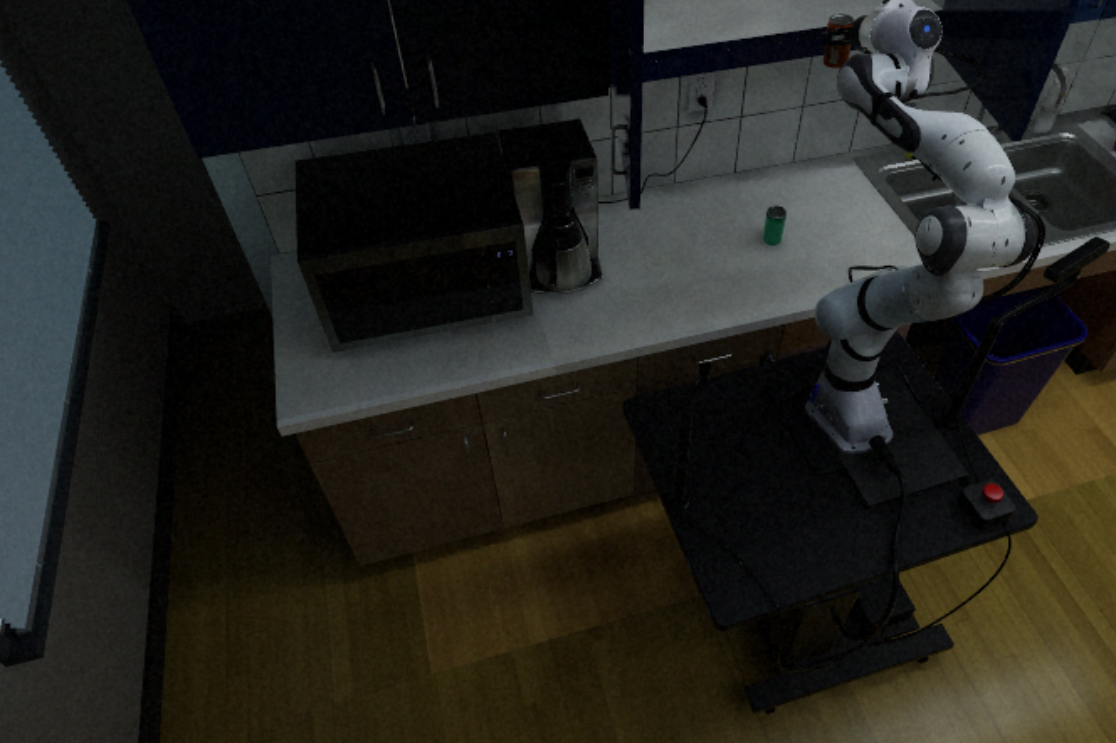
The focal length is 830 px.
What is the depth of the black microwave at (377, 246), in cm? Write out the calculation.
Physical size ≈ 50.8 cm
Opposite edges: (297, 258), (524, 226)
Apparent size = √((524 − 297)² + (258 − 226)²) = 229 px
Distance from the camera = focal length × physical size / apparent size = 830 × 50.8 / 229 = 184.1 cm
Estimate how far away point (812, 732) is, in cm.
234.3
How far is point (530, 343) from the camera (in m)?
2.149
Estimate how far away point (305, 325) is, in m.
2.178
